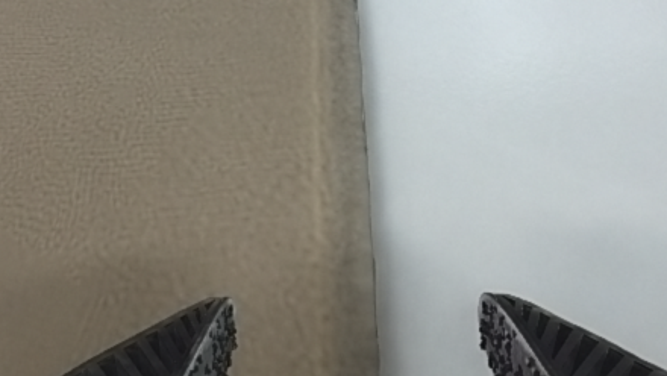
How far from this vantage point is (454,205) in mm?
157

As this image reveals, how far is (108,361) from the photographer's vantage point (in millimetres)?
84

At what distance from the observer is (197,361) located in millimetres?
84

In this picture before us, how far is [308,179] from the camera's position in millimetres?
151

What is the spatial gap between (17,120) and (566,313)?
0.561ft

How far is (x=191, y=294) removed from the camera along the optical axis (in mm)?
141

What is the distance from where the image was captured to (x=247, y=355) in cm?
13.6

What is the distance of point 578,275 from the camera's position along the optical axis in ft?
0.493

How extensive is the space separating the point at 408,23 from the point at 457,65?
2.4cm

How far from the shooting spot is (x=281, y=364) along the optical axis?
0.136 metres

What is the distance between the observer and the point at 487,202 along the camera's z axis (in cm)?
15.7

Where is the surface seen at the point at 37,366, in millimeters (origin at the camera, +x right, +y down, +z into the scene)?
(-73, 42, 136)

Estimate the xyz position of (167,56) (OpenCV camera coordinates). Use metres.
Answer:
(-0.055, -0.045, 0.166)

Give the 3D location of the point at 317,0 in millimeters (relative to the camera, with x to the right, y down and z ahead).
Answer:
(-5, -67, 170)
